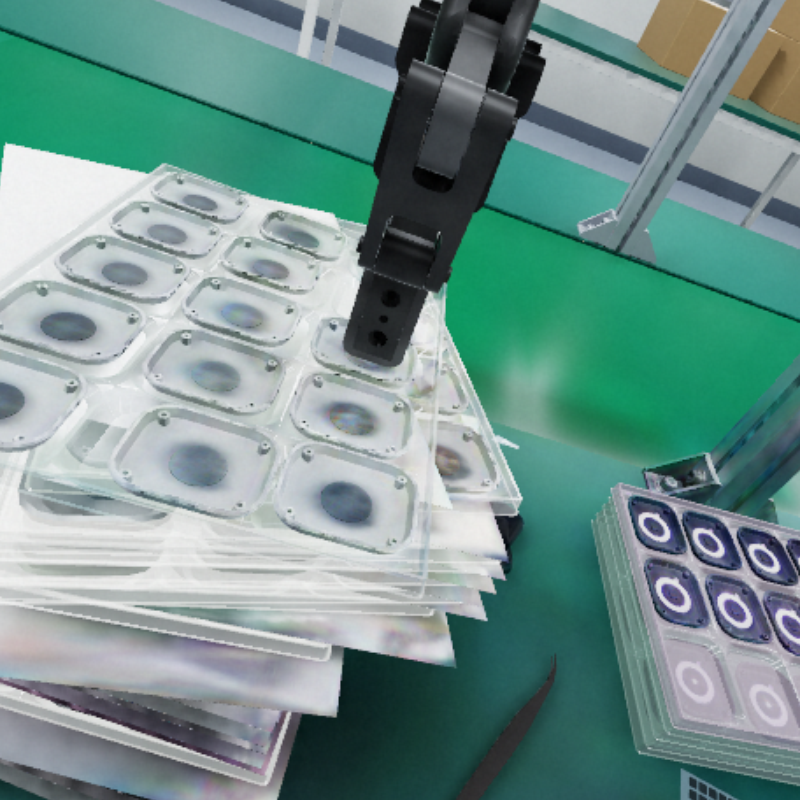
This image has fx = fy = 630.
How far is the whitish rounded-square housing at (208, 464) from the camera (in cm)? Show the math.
Actual span ≈ 4.1 cm
Edge pixels: (121, 439), (271, 482)
Span in the image = √((271 - 121)² + (482 - 439)²) = 156 px
Depth = focal length · actual span / span in the image = 630 · 4.1 / 156 = 16.6 cm
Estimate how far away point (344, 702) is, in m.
0.32
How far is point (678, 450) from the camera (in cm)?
59.1
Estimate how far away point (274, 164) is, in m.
0.75
